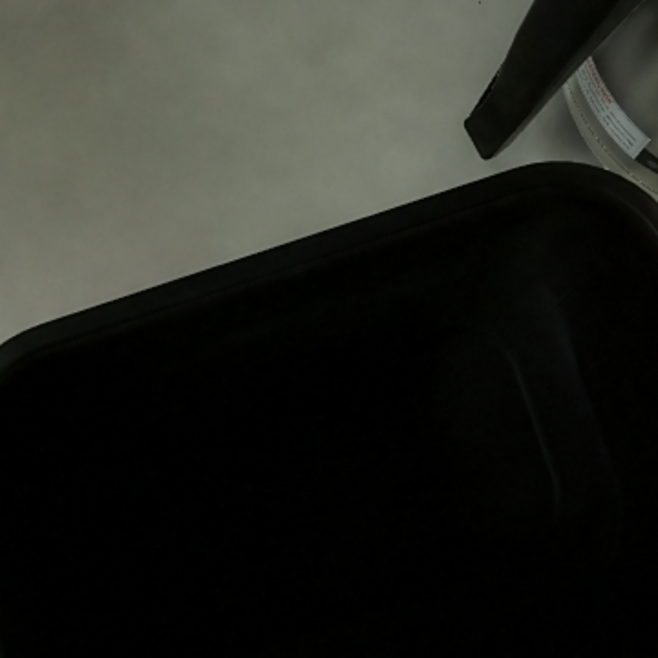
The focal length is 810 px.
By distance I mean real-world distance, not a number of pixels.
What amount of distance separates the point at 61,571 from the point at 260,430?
0.134 meters

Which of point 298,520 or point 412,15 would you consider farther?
point 412,15

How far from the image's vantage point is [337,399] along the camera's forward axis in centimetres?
35.4

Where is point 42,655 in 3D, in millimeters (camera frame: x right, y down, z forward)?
(-72, 82, 204)

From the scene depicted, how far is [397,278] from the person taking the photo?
0.800 feet

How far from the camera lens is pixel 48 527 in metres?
0.232

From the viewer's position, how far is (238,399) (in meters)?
0.350

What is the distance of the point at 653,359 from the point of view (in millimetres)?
221

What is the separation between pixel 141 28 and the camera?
0.393m

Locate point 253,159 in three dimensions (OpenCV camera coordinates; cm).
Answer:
(-3.4, -7.7, 38.0)

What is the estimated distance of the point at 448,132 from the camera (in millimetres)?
378

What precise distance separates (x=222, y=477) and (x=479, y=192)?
19.7cm

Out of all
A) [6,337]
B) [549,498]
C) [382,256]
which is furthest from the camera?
[6,337]

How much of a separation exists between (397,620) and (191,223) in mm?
196

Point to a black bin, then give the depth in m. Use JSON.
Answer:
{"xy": [300, 445], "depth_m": 0.351}

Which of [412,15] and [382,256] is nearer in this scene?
[382,256]

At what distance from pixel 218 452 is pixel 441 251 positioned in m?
0.164

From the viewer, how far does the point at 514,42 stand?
275mm
